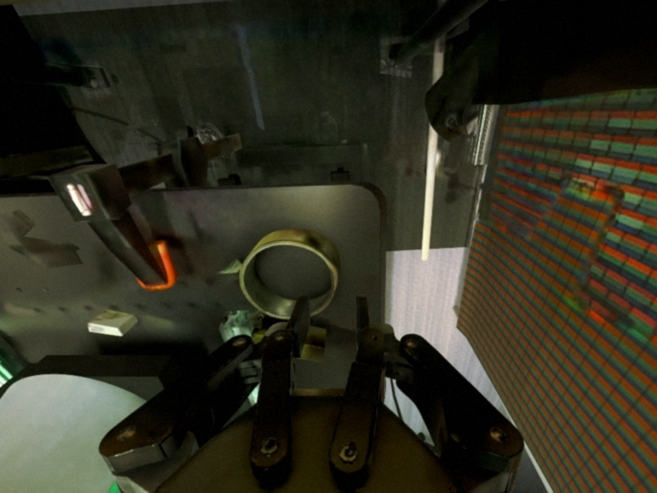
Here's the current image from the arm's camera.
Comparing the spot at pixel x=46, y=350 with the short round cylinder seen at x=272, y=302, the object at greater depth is the spot at pixel x=46, y=350.
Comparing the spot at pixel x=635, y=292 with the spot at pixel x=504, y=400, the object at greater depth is the spot at pixel x=504, y=400.
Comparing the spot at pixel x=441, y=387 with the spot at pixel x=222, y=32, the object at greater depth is the spot at pixel x=222, y=32.
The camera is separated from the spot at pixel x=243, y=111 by 95.0 centimetres.
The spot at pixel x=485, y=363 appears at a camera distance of 95.0 centimetres.
